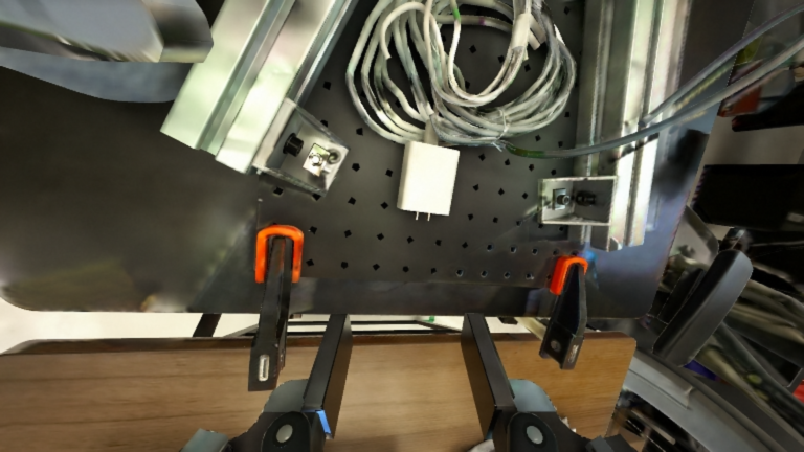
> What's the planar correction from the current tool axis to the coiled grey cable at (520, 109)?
87 mm right; 87 mm up
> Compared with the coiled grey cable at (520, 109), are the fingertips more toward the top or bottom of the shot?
Bottom
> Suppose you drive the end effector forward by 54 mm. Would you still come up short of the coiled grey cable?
Yes
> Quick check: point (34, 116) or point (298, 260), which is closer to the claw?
Point (298, 260)
